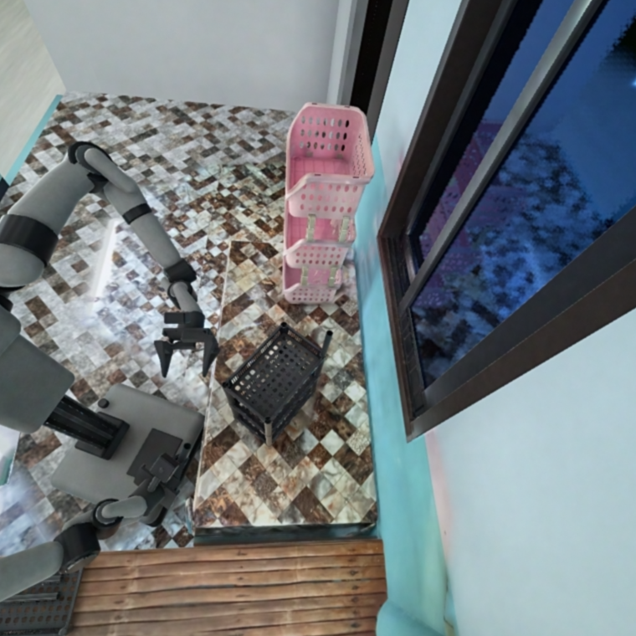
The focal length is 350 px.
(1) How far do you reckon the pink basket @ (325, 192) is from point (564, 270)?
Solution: 67.9cm
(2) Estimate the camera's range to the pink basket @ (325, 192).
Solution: 99.0cm
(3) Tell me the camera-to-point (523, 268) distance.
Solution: 54.7cm
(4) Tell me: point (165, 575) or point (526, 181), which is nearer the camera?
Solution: Point (526, 181)
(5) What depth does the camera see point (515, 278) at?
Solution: 56.6cm
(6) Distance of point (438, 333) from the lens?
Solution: 82.9cm
